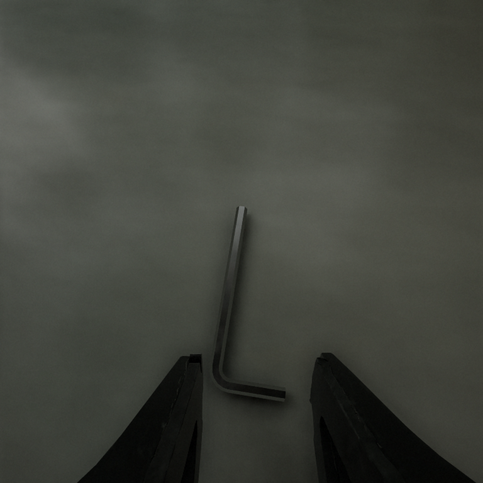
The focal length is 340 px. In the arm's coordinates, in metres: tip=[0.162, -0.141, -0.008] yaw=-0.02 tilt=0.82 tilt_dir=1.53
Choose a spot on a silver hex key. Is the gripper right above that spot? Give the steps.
Silver hex key: pixel (231, 273)
Spot straight below the gripper: (252, 371)
Offset right in the picture ≈ -0.007 m
Offset up in the picture ≈ 0.031 m
Picture right, in the arm's axes = (cos(yaw), sin(yaw)) = (cos(-0.02), sin(-0.02)) = (1.000, -0.020)
Picture up, in the arm's axes = (-sin(yaw), cos(yaw)) = (0.020, 1.000)
Move = offset right × picture right + offset up × picture up = -0.007 × (1.000, -0.020) + 0.031 × (0.020, 1.000) = (-0.006, 0.031) m
Target = tip + move = (0.162, -0.141) + (-0.006, 0.031) = (0.156, -0.110) m
Length of the move = √((-0.006)² + 0.031²) = 0.032 m
Lined up (within 0.02 m)? 0.032 ≥ 0.02, so no
